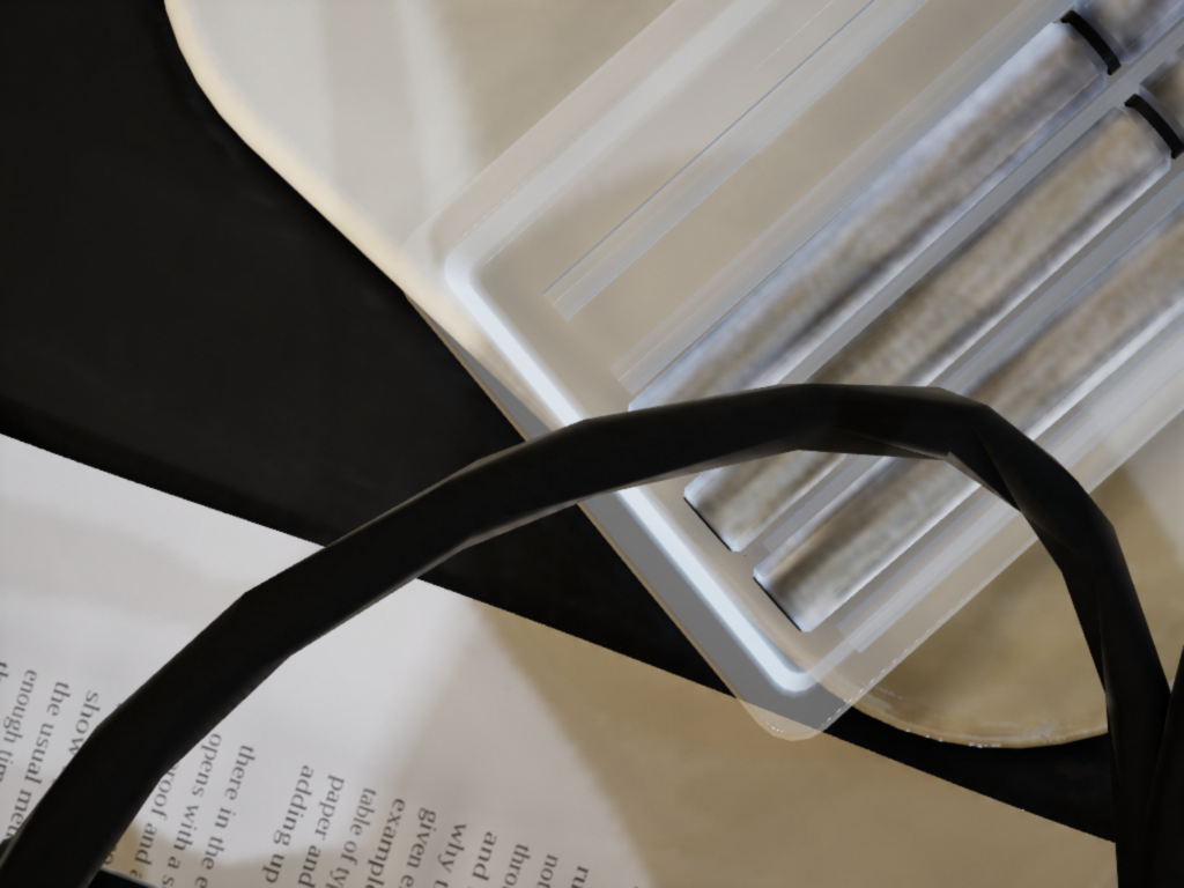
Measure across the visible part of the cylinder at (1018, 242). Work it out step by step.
True size ~ 1.0 cm
Endpoints: (993, 214), (1048, 276)
Size in the image = sqrt((1048 - 993)**2 + (276 - 214)**2) = 83 px
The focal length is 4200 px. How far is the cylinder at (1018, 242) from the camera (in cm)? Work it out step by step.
Distance from the camera = focal length * true size / size in the image = 4200 * 1.0 / 83 = 50.6 cm
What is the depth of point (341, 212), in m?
0.541
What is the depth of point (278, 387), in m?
0.551
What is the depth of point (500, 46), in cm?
54.0
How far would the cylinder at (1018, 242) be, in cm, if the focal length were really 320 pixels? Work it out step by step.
Distance from the camera = focal length * true size / size in the image = 320 * 1.0 / 83 = 3.9 cm
